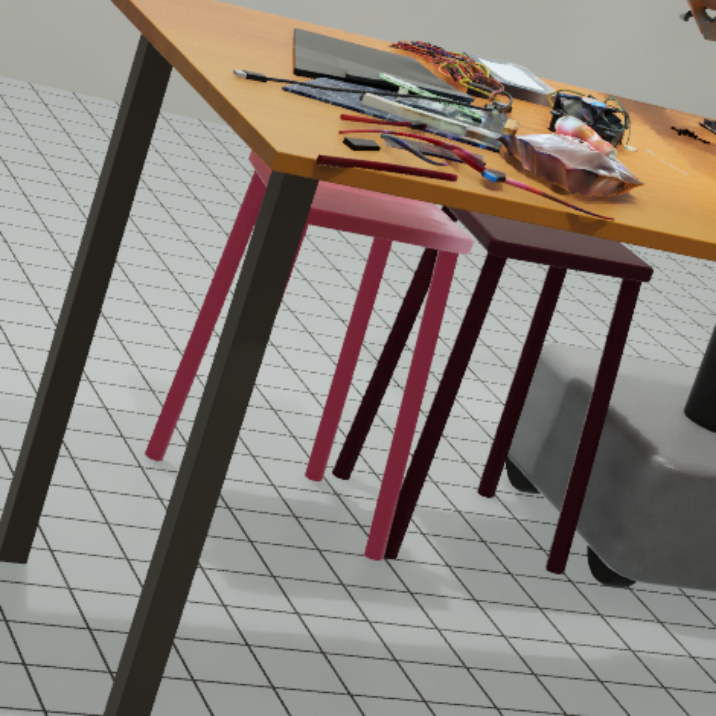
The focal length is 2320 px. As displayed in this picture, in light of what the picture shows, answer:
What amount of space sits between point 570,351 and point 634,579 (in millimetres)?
502

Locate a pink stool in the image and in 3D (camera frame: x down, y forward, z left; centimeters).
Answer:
(369, 212), at (-20.9, 332.9, -1.6)

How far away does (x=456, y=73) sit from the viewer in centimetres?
301.6

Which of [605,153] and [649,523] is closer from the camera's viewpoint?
[605,153]

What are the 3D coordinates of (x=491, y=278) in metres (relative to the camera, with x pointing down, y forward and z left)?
(-0.119, 3.434, -0.197)

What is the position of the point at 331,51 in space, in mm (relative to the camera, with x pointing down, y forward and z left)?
(-389, 2941, 34)

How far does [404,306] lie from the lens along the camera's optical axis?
369.7cm

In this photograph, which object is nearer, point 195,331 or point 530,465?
point 195,331

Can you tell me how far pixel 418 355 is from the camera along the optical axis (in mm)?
3424

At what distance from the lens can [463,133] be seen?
8.849ft

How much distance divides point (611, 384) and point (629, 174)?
34.23 inches

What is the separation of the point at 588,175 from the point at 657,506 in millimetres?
1109

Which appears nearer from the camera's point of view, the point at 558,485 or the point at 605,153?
the point at 605,153

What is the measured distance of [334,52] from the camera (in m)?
2.937

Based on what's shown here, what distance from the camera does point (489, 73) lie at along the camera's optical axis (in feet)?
10.071

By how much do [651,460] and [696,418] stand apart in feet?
0.800

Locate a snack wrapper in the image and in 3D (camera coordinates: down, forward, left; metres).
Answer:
(567, 159), at (-0.225, 2.608, -0.236)

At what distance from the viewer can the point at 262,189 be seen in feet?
11.410

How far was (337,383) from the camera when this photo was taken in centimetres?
368.6
